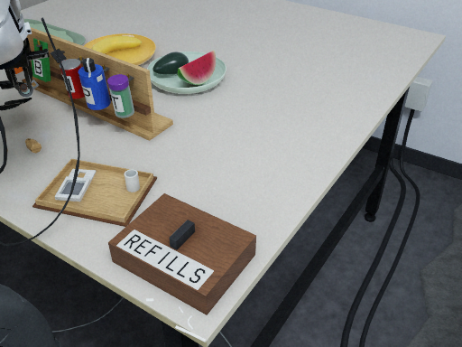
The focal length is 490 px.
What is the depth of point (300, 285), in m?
1.301
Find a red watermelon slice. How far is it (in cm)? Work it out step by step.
Location: (189, 71)
Edge pixels: (194, 59), (205, 82)
Size in pixels = √((205 − 194)² + (82 − 59)²) = 25 px
Physical size ≈ 6.0 cm
Depth = focal length × physical size ÷ size in pixels = 490 × 6.0 ÷ 25 = 117.6 cm
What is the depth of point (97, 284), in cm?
164.0
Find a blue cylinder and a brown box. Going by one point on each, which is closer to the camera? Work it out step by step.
Blue cylinder: pixel (85, 71), depth ≈ 95.4 cm
Brown box: pixel (195, 273), depth ≈ 69.0 cm
Depths: 69.0 < 95.4
Closer: brown box
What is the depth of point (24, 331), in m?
0.990
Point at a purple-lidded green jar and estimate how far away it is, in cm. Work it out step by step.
Location: (120, 84)
Edge pixels: (120, 74), (121, 117)
Size in pixels = √((121 − 120)² + (117 − 74)²) = 43 px
Physical size ≈ 8.3 cm
Depth = focal length × physical size ÷ size in pixels = 490 × 8.3 ÷ 43 = 94.6 cm
